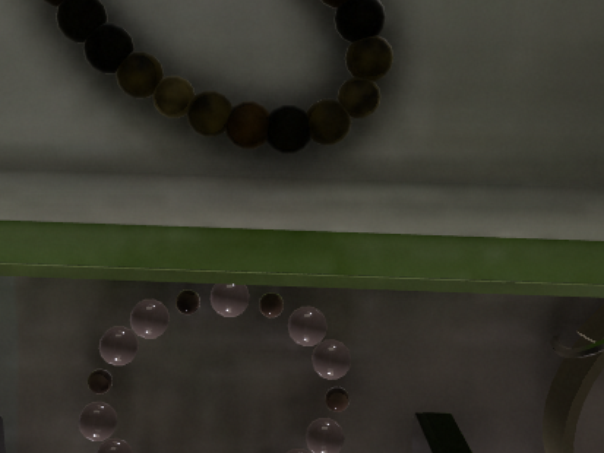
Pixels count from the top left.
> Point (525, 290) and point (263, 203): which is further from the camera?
point (263, 203)
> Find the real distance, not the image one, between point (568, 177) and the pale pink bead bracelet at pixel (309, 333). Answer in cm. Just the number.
6.4
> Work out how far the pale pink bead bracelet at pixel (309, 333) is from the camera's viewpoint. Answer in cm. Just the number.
17.0
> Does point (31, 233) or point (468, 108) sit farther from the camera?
point (468, 108)
